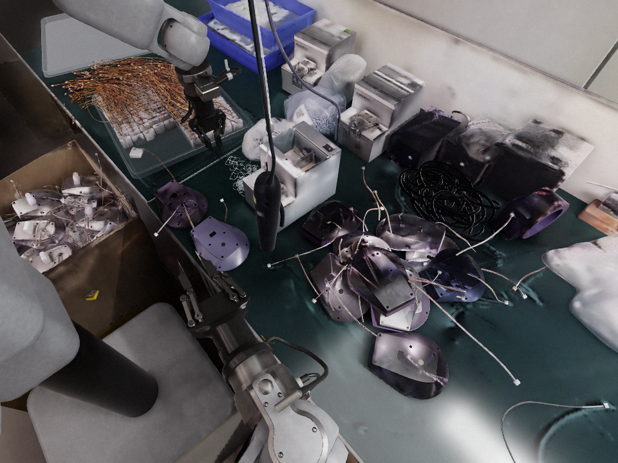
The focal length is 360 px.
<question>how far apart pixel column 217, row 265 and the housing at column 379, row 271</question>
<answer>332 mm</answer>
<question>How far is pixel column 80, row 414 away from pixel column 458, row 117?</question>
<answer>1382 mm</answer>
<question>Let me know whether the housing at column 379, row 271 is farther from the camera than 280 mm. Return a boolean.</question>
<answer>true</answer>
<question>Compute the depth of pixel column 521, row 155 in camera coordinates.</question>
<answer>781 mm</answer>
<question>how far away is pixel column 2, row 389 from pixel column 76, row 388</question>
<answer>218 mm</answer>
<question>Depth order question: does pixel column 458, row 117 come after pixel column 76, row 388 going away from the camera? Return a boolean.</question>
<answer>true</answer>
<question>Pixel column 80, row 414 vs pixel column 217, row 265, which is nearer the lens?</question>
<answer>pixel column 217, row 265</answer>
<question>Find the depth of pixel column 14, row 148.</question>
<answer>1980 mm</answer>
